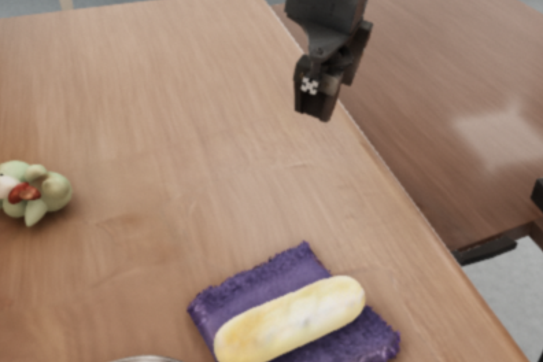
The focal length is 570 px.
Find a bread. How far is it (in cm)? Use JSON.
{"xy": [294, 314], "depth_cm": 35.6}
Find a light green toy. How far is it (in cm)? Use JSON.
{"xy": [23, 196], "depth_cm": 44.2}
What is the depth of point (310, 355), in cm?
35.9
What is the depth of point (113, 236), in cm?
45.0
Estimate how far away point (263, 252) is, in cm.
44.1
